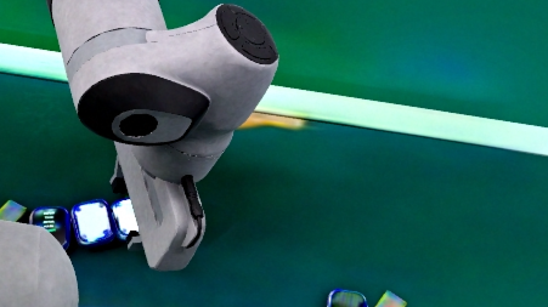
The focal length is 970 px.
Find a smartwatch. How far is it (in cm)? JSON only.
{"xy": [100, 231], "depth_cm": 103.3}
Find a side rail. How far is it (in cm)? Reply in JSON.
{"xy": [467, 125], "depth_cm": 121.4}
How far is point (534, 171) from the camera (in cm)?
119.3
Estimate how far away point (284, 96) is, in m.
1.196
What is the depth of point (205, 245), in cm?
106.0
